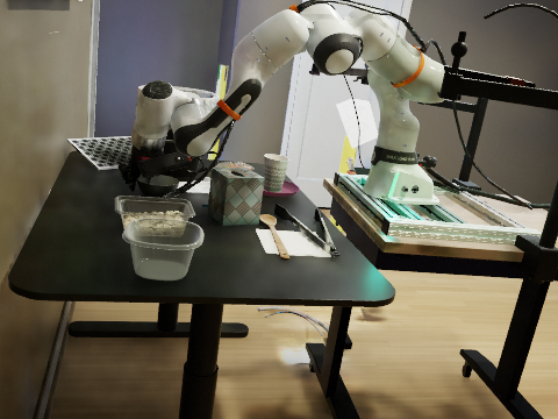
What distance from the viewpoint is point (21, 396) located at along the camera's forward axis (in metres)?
1.340

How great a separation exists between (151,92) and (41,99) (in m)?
0.286

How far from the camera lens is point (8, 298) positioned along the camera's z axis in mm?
1123

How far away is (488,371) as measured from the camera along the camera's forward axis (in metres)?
2.101

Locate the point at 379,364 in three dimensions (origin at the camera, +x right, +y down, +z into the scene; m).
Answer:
(0.403, 0.625, 2.277)

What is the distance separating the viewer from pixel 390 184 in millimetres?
1599

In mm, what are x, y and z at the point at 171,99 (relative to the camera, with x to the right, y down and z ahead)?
(-260, -265, 1353)

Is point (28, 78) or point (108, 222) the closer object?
point (28, 78)

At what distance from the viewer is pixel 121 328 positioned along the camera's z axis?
2.195m

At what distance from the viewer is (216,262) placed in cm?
125.2

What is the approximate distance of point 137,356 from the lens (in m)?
2.081

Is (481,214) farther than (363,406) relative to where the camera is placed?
No

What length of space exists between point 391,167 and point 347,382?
36.75 inches

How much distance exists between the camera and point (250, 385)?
2012 mm

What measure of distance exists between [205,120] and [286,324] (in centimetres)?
137.1

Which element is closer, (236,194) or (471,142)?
(236,194)

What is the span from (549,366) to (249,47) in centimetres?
199.4
